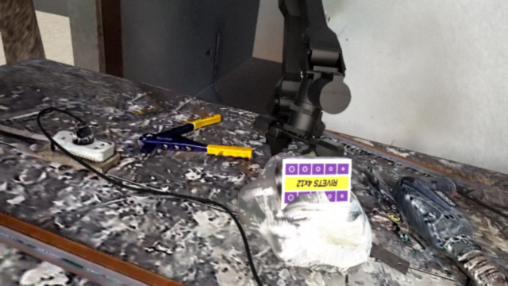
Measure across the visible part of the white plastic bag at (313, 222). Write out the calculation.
Actual size ≈ 20.1 cm
Edges: (261, 171), (361, 268)
Apparent size = √((361 − 261)² + (268 − 171)²) = 139 px
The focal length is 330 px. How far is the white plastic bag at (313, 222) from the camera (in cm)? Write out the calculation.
Depth = focal length × actual size / apparent size = 330 × 20.1 / 139 = 47.7 cm
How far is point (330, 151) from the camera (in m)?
0.608
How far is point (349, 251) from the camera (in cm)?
46.6
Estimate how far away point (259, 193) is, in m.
0.503
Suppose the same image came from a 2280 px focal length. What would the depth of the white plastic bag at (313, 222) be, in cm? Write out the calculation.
Depth = focal length × actual size / apparent size = 2280 × 20.1 / 139 = 329.7 cm
